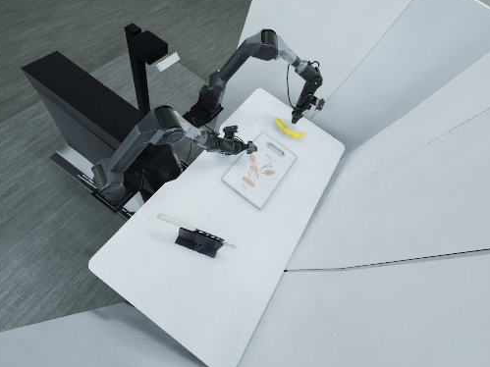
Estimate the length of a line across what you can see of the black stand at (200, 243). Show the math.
True span ~ 15.3 cm
Opposite edges: (178, 235), (216, 250)
Apparent span = sqrt((216 - 178)**2 + (250 - 235)**2) = 41 px
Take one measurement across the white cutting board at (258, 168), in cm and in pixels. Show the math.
True span ~ 22.2 cm
Opposite edges: (241, 155), (279, 184)
Apparent span = sqrt((279 - 241)**2 + (184 - 155)**2) = 48 px
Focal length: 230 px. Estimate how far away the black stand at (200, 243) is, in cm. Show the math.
Distance from the camera = focal length * true span / apparent span = 230 * 15.3 / 41 = 85.8 cm
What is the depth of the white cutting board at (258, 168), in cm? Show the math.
Distance from the camera = focal length * true span / apparent span = 230 * 22.2 / 48 = 106.4 cm
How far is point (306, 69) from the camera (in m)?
0.890
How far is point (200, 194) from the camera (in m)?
0.957
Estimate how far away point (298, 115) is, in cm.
103.6
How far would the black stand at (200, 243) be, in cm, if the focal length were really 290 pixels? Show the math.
Distance from the camera = focal length * true span / apparent span = 290 * 15.3 / 41 = 108.2 cm
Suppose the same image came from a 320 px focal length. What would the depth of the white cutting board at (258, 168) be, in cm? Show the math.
Distance from the camera = focal length * true span / apparent span = 320 * 22.2 / 48 = 148.0 cm
